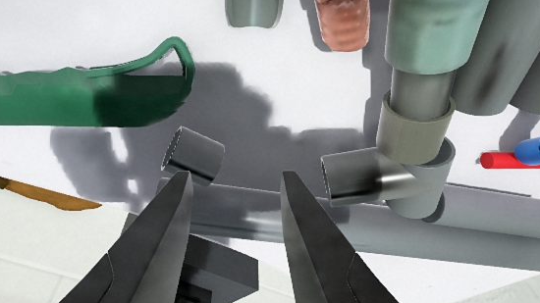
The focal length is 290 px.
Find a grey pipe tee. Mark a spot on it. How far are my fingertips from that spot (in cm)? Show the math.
Where the fingertips would meet: pixel (236, 181), depth ~ 9.9 cm
Grey pipe tee: pixel (378, 173), depth ~ 16.6 cm
Ahead = object depth - fingertip depth = 16.6 - 9.9 = 6.7 cm
Right of the fingertips ~ 7.9 cm
Down from the fingertips ~ 0.5 cm
Total distance = sqrt(ahead**2 + right**2 + down**2) = sqrt(6.7**2 + 7.9**2 + 0.5**2) = 10.4 cm
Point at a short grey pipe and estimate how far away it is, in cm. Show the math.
Position in the image: (515, 214)
Opposite edges: (489, 231), (495, 192)
Size in pixels = sqrt((495 - 489)**2 + (231 - 192)**2) = 39 px
Physical size ~ 2.7 cm
Distance from the camera = focal length * physical size / size in pixels = 290 * 2.7 / 39 = 20.1 cm
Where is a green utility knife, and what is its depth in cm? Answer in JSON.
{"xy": [83, 88], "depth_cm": 14.1}
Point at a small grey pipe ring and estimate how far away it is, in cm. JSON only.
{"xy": [200, 156], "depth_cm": 16.4}
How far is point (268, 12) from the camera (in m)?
0.131
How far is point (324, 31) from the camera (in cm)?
12.5
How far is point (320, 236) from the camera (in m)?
0.069
